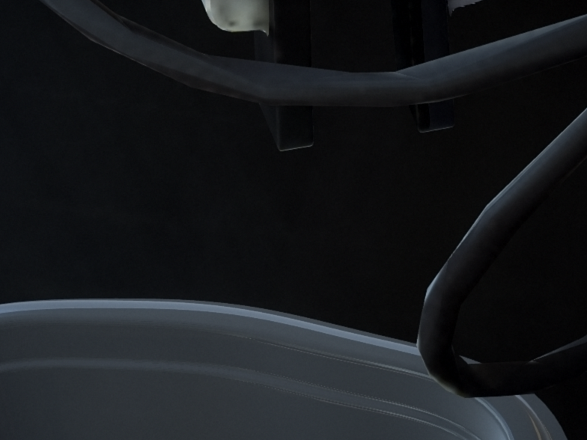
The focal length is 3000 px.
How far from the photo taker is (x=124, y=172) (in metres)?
0.783

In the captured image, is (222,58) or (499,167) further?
(499,167)

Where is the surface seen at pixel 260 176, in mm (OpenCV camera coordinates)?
(-8, -11, 779)

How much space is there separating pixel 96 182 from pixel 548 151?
0.464 m

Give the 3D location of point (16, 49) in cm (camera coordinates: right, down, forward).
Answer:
(-7.6, -4.7, 82.6)

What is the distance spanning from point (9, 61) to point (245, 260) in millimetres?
108

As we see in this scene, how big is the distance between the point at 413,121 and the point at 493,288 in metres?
0.069

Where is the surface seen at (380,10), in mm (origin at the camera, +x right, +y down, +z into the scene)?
(24, -58, 831)

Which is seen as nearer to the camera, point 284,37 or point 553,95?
point 284,37

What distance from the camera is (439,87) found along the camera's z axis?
332mm

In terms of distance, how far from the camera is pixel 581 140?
31.9cm

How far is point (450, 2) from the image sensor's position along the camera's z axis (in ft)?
1.858

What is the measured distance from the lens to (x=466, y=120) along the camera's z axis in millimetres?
792

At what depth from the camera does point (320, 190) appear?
774 mm

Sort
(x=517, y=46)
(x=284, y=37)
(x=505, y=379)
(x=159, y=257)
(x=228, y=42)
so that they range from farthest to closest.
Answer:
(x=228, y=42) > (x=159, y=257) > (x=284, y=37) > (x=505, y=379) > (x=517, y=46)

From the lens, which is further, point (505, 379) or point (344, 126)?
point (344, 126)

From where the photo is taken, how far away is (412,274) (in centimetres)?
74.7

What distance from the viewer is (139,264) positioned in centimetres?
75.5

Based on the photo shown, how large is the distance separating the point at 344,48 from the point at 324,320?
0.110 metres

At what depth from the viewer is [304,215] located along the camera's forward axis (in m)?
0.766

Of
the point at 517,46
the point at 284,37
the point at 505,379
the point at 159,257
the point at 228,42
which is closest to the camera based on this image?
the point at 517,46

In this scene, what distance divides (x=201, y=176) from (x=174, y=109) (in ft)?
0.098

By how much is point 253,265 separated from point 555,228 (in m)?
0.077
